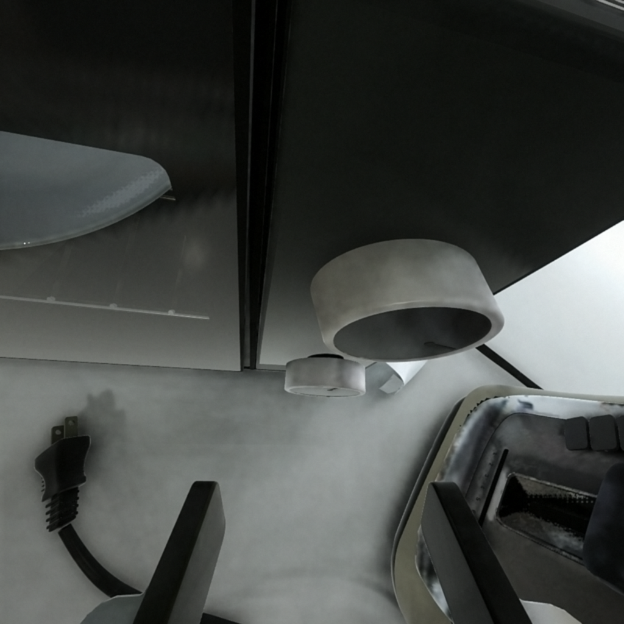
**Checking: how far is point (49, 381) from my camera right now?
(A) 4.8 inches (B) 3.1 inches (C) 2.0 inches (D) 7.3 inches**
D

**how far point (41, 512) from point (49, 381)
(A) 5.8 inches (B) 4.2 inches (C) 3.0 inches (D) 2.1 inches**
C

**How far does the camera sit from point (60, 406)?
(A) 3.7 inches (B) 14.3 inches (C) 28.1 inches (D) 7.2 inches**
D

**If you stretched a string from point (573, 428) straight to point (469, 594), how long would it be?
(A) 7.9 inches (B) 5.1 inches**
B

